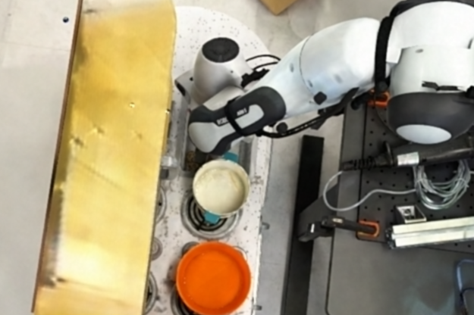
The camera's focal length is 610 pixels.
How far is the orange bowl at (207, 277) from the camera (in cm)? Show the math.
Real size ~ 16.2 cm
Opposite edges: (175, 279), (251, 279)
Size in the image = 251 - 175 = 76 px
Distance = focal length * real size / size in the image = 610 * 16.2 / 76 = 130.0 cm
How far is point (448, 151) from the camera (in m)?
1.146
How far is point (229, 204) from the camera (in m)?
1.367
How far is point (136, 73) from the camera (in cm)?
99.3
